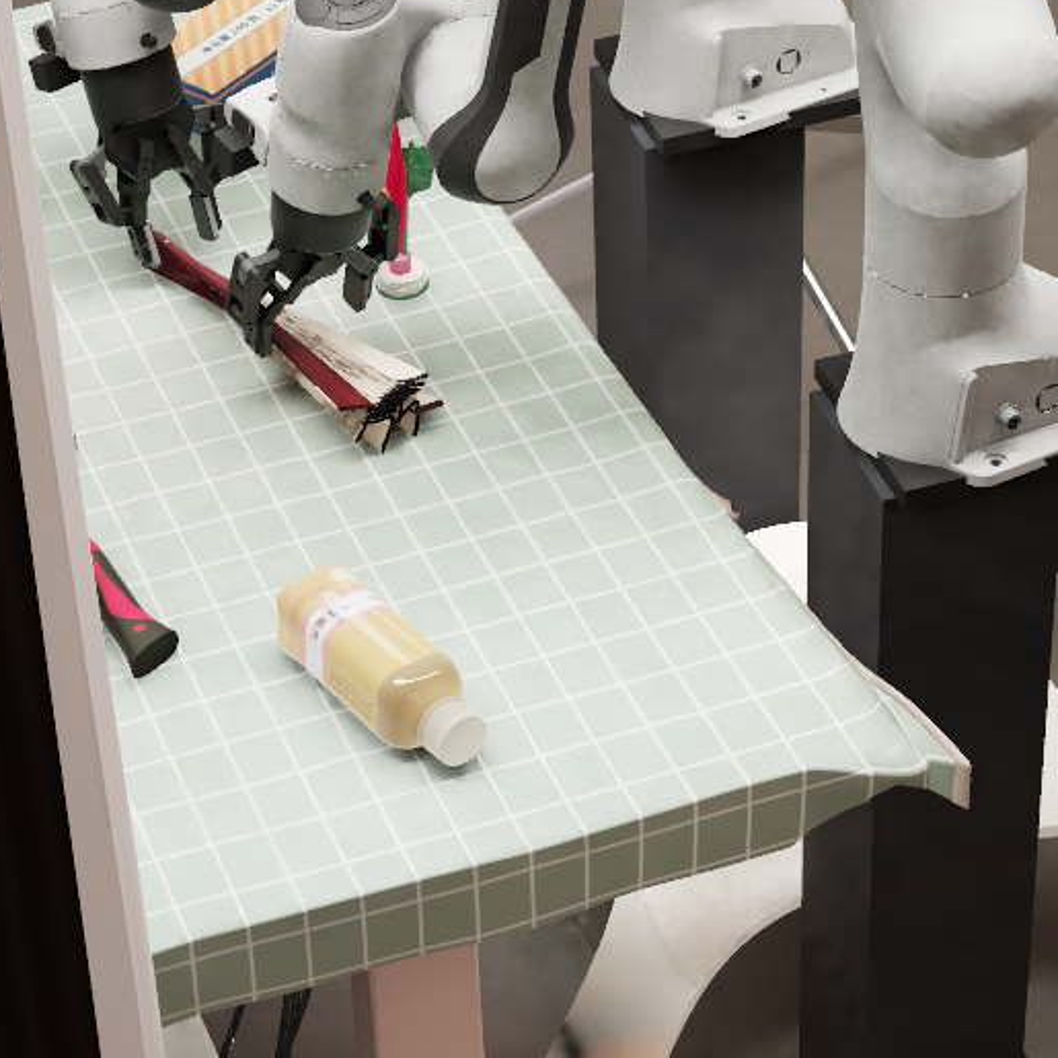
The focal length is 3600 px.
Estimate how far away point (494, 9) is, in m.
2.41
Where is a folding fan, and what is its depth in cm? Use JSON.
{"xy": [368, 379], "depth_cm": 265.9}
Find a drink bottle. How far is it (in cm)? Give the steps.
Position in the image: (360, 637)
Endpoints: (330, 690), (398, 614)
Size in the image = √((398 - 330)² + (690 - 614)²) = 102 px
True size ≈ 6.8 cm
Distance from the camera = focal length × true size / size in the image = 3600 × 6.8 / 102 = 240.0 cm
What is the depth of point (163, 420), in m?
2.71
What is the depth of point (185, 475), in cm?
265.6
